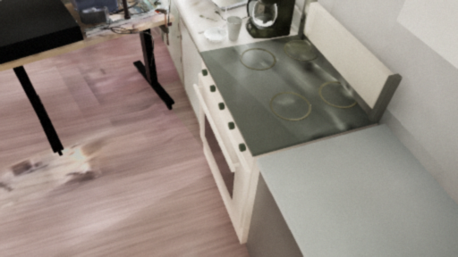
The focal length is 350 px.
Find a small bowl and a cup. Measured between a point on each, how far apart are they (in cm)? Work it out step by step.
Small bowl: pixel (216, 33), depth ≈ 206.0 cm
Cup: pixel (233, 26), depth ≈ 192.6 cm
Difference across the image ≈ 9.9 cm
Depth difference = 206.0 - 192.6 = 13.4 cm
Straight-line distance = √(difference across the image² + depth difference²) = √(9.9² + 13.4²) = 16.7 cm
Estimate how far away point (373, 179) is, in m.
1.403
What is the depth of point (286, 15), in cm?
198.3
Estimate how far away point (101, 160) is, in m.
2.527
